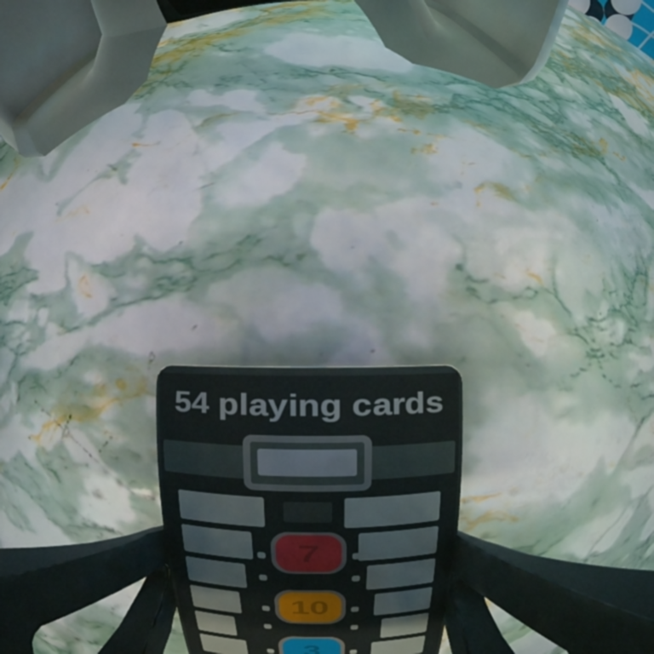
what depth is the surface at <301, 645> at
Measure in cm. 5.7 cm
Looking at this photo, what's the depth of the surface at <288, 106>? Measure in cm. 13.0 cm
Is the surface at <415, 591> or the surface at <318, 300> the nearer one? the surface at <415, 591>
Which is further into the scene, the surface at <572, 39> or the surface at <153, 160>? the surface at <572, 39>
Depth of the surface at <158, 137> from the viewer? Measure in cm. 12.6 cm
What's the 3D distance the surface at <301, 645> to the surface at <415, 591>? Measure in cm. 3.3 cm
